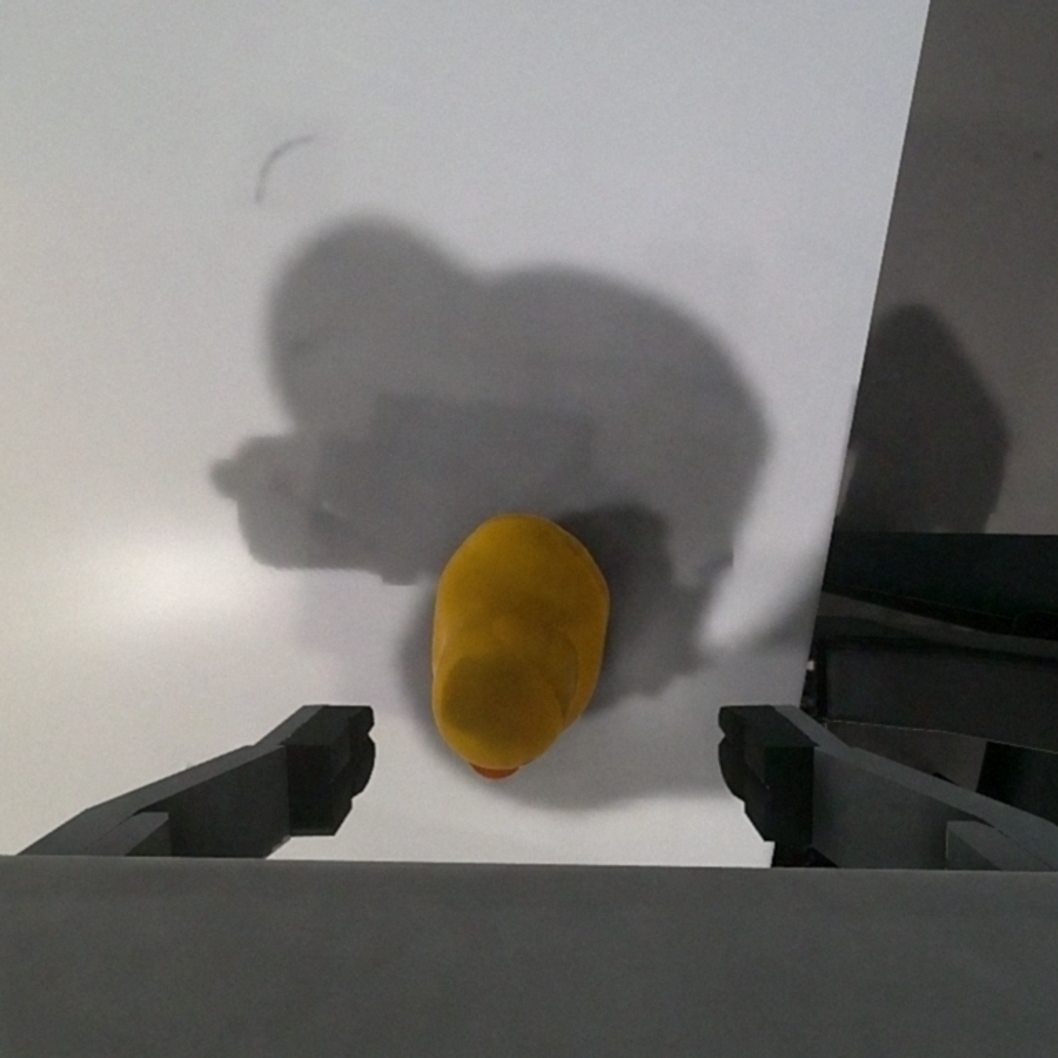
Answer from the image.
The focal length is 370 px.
1. The yellow duck toy width (mm)?
about 64 mm
